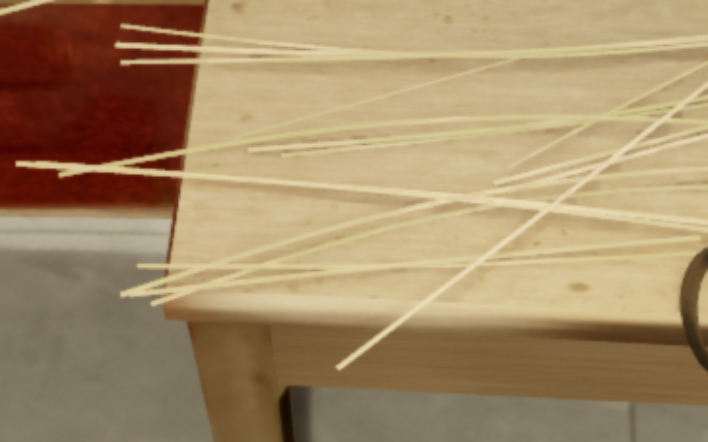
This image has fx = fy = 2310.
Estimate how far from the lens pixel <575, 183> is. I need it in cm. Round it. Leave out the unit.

117

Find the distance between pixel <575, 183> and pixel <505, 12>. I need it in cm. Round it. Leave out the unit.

12

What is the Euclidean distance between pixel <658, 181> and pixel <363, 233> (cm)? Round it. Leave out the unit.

15

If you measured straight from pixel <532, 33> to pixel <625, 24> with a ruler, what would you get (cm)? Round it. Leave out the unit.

5

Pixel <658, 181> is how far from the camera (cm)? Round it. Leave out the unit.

117

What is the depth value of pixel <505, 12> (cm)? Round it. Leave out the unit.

125

